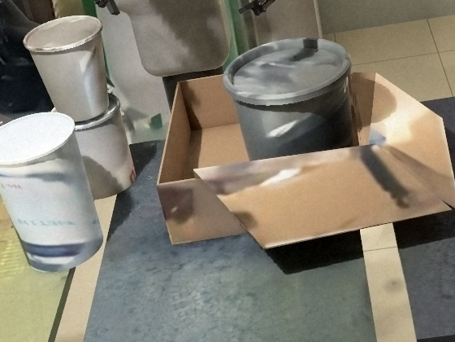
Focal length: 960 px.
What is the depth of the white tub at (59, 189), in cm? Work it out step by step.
True span ≈ 24.0 cm
Edges: (22, 116), (62, 271)
Span in the image = √((62 − 22)² + (271 − 116)²) = 160 px
Distance from the camera = focal length × true span ÷ span in the image = 960 × 24.0 ÷ 160 = 144.0 cm
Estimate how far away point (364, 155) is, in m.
1.36
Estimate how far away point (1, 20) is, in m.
2.94
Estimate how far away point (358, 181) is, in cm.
135.2
